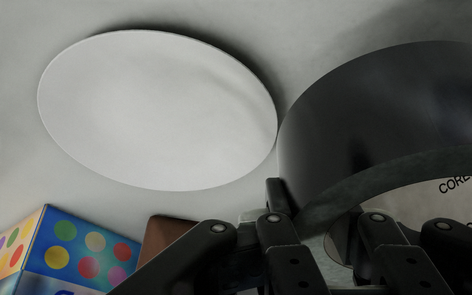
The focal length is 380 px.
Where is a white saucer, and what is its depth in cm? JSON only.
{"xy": [153, 128], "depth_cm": 25.0}
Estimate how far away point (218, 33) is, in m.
0.197
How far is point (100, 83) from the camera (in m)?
0.217
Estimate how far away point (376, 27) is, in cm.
19.3
